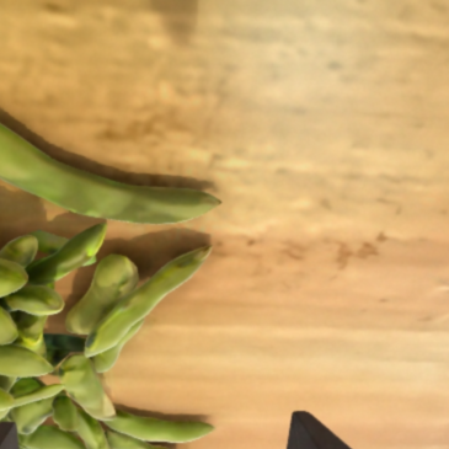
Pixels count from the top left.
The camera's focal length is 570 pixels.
Q: From the tips of the fingers, how far is it to the green bean pod at x=23, y=159?
a: 0.049 metres b: 0.076 metres
A: b
Q: How much lateral travel brings the tool tip in line with the pod at x=183, y=270?
A: Right: 0.008 metres.
Q: Along the gripper's pointing direction, would the pod at x=183, y=270 lie beyond a 0.2 metres advance?
a: Yes b: No
A: b
Q: What is the projected distance from the fingertips to pixel x=30, y=359 along the approach direction?
a: 0.236 metres b: 0.061 metres c: 0.120 metres
A: b
